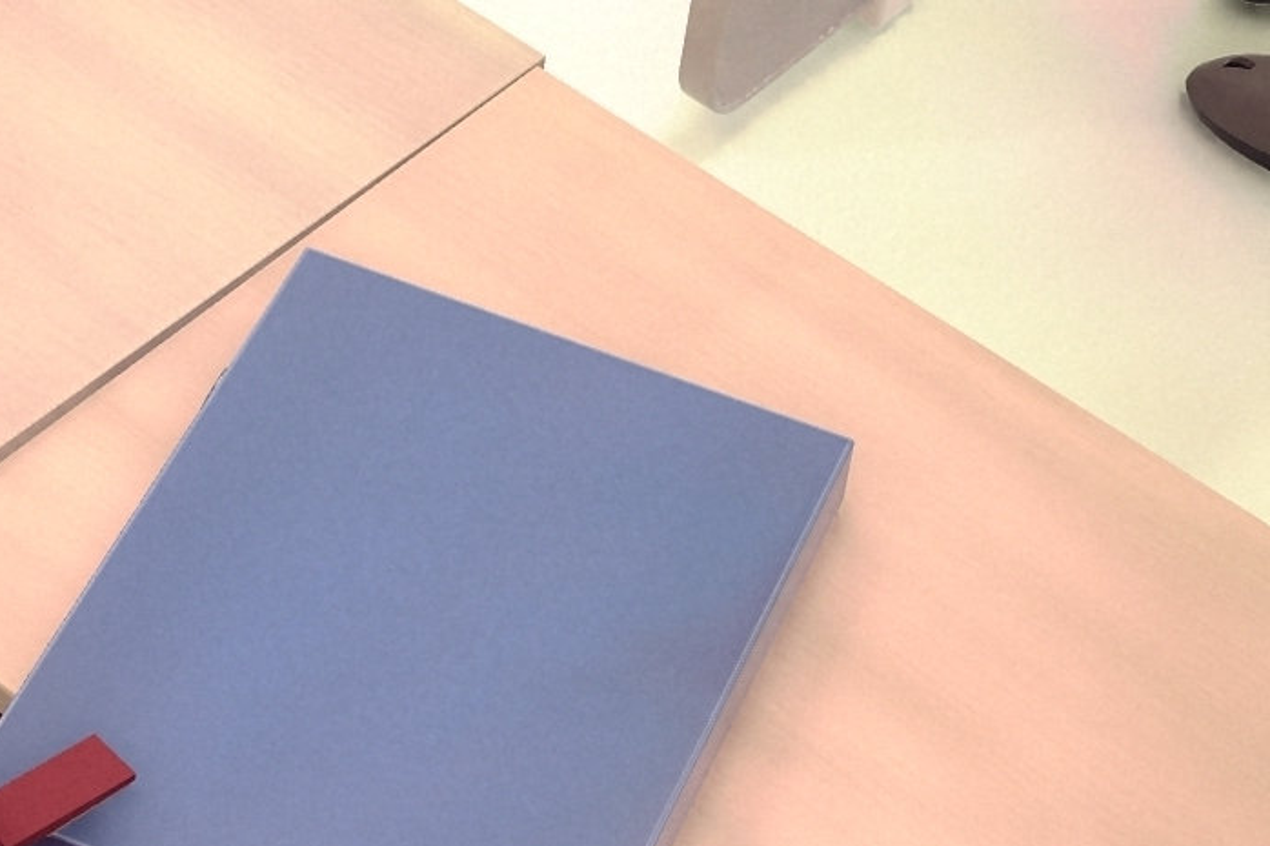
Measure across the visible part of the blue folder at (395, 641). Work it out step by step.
Physical span: about 24.2 cm
Edges: (133, 512), (698, 791)
Span in the image = sqrt((698 - 133)^2 + (791 - 512)^2) = 630 px
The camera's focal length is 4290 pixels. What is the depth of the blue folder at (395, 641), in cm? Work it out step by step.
Distance from the camera = focal length * physical span / span in the image = 4290 * 24.2 / 630 = 164.8 cm
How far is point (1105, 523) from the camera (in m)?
1.716
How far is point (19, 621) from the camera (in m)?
1.645
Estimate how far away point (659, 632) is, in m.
1.612
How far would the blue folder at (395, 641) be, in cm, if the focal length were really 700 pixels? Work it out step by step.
Distance from the camera = focal length * physical span / span in the image = 700 * 24.2 / 630 = 26.9 cm
